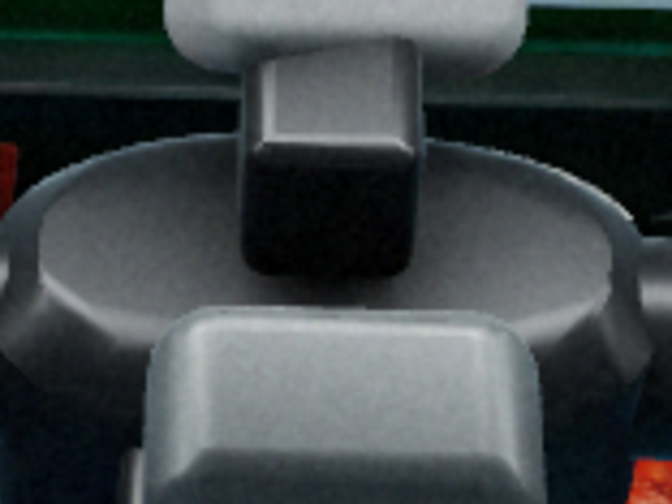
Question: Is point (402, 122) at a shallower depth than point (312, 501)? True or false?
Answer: false

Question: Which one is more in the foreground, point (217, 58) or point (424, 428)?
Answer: point (424, 428)

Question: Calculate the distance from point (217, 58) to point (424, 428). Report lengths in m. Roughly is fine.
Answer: 0.3 metres

